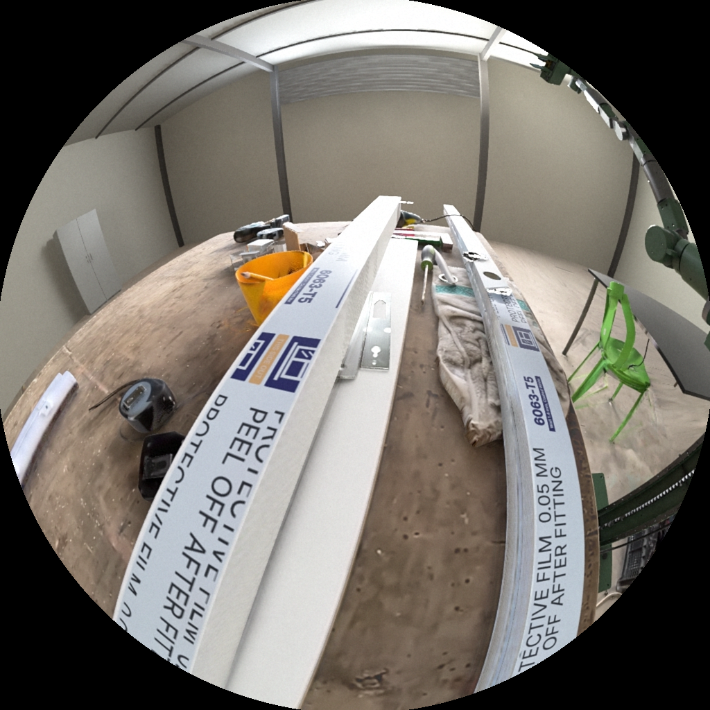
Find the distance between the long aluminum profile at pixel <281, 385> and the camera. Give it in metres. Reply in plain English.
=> Estimated at 0.126m.
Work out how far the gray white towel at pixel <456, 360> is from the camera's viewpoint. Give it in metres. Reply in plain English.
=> Looks like 0.277m.
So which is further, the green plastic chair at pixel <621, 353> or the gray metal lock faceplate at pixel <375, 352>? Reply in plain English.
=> Farther: the green plastic chair
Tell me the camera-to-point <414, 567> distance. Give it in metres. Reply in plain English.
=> The depth is 0.132m.
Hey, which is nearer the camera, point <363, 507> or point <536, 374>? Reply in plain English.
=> Point <363, 507>.
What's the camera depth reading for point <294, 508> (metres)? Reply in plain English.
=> Its depth is about 0.128m.
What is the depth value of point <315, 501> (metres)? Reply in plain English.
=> It's about 0.132m away.
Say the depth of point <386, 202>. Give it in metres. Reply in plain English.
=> Around 0.443m.
